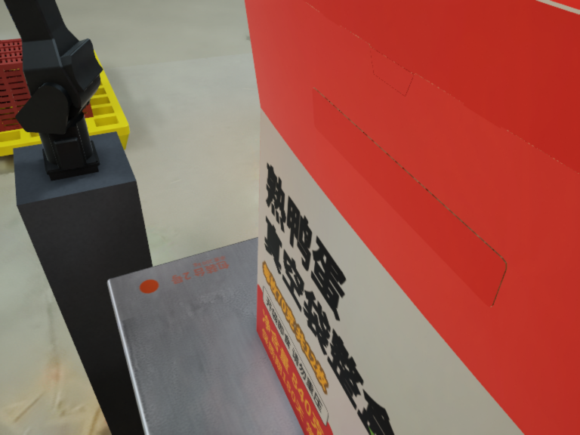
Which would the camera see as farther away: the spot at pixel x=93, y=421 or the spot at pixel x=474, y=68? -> Comparing the spot at pixel x=474, y=68 and the spot at pixel x=93, y=421, the more distant object is the spot at pixel x=93, y=421.
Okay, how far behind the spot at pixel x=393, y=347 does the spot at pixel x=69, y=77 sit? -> The spot at pixel x=69, y=77 is more remote from the camera than the spot at pixel x=393, y=347 by 12.4 inches.
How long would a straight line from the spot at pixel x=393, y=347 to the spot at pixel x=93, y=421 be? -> The 3D distance between the spot at pixel x=393, y=347 and the spot at pixel x=93, y=421 comes to 46.0 inches.
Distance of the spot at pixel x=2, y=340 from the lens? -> Measured from the camera, the spot at pixel x=2, y=340 is 50.3 inches away.
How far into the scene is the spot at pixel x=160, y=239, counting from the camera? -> The camera is separated from the spot at pixel x=160, y=239 by 64.3 inches.
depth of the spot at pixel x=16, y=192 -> Relative to the camera, the spot at pixel x=16, y=192 sits at a depth of 21.9 inches.
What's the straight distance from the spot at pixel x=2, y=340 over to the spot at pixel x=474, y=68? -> The spot at pixel x=2, y=340 and the spot at pixel x=474, y=68 sit about 59.3 inches from each other.
